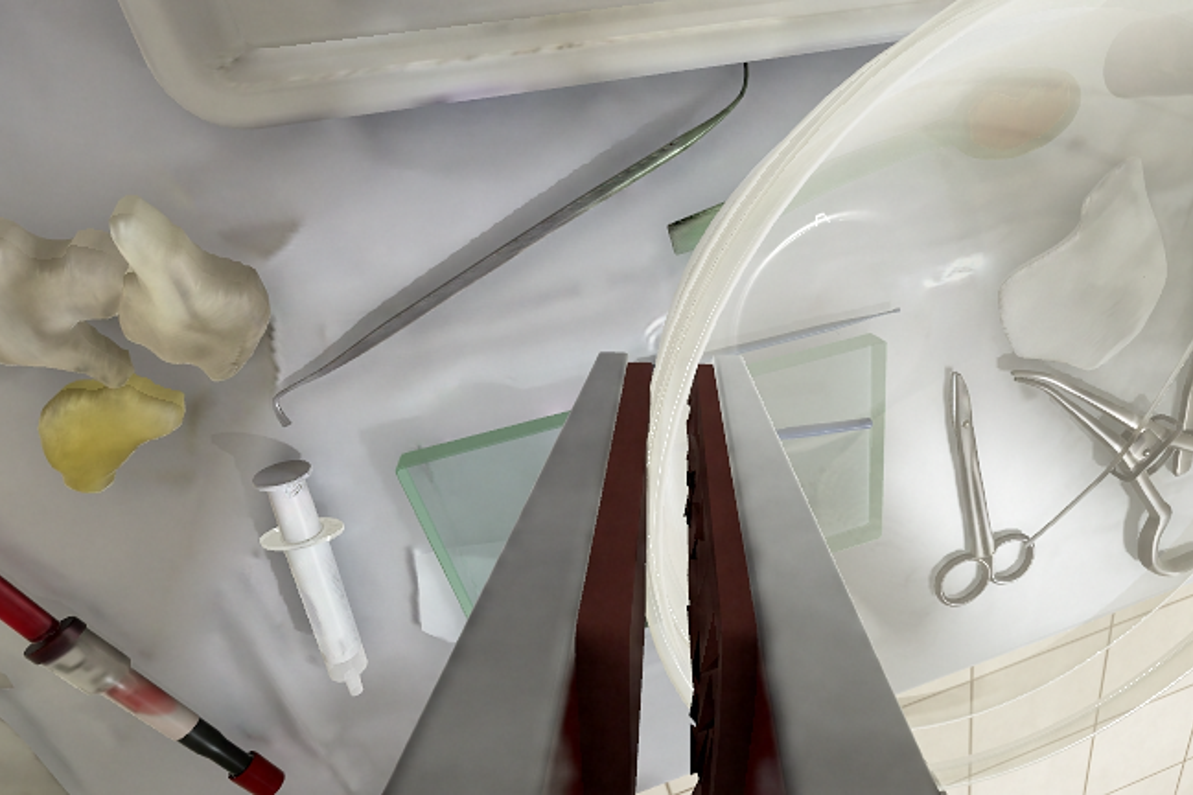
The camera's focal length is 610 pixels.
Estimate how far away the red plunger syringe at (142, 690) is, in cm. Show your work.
True span ≈ 6.3 cm
Opposite edges: (48, 636), (229, 740)
Apparent span = sqrt((229 - 48)^2 + (740 - 636)^2) = 209 px
Depth = focal length * true span / apparent span = 610 * 6.3 / 209 = 18.4 cm
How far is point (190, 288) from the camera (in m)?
0.137
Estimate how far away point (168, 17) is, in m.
0.121
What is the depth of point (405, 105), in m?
0.136
